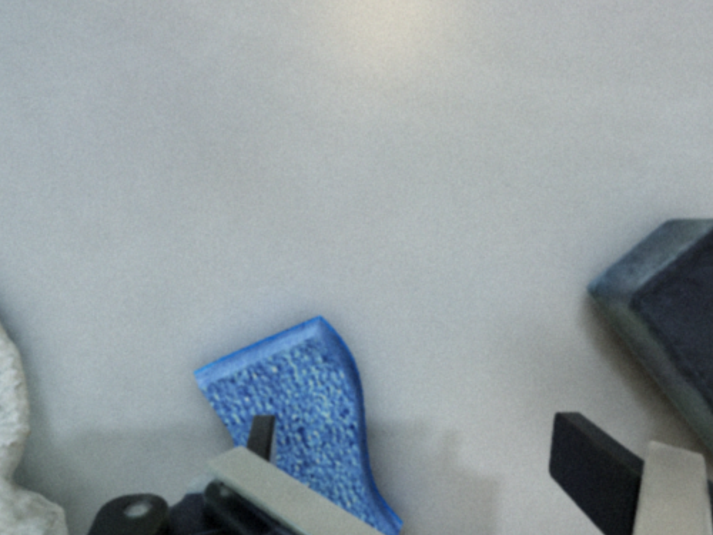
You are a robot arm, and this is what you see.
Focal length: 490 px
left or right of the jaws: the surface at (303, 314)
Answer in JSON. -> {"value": "left"}
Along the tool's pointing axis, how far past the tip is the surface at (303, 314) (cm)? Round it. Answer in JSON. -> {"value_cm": 7}
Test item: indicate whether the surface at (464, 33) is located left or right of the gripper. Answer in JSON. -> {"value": "right"}
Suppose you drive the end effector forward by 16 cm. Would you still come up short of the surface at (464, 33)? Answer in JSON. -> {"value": false}
